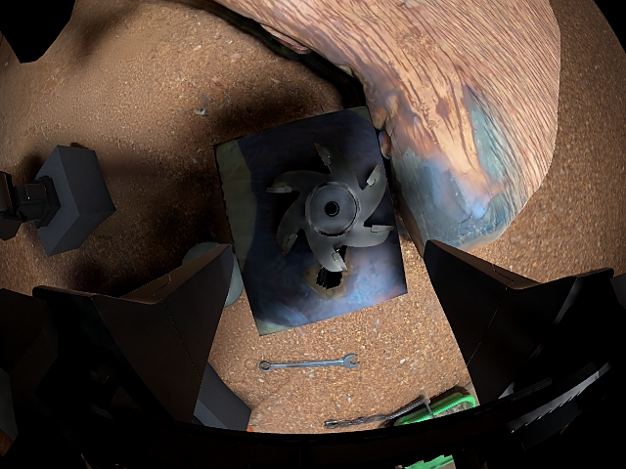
Input: Please tell me whether the silver open end wrench near [325, 363] or the surface at [521, 313] is farther from the camera.
Output: The silver open end wrench near [325, 363].
Input: Judging from the image, how far is the surface at [115, 192] from the silver open end wrench near [325, 363]?
Output: Approx. 48.4 cm.
Input: Depth of the surface at [241, 324] from the viewer?
Output: Approx. 41.6 cm.
Input: how far away is the surface at [115, 192] from the camera in this shot
Output: Approx. 38.1 cm.
Input: Is the surface at [440, 388] or is the surface at [390, 261] the farther one from the camera?
Output: The surface at [440, 388].
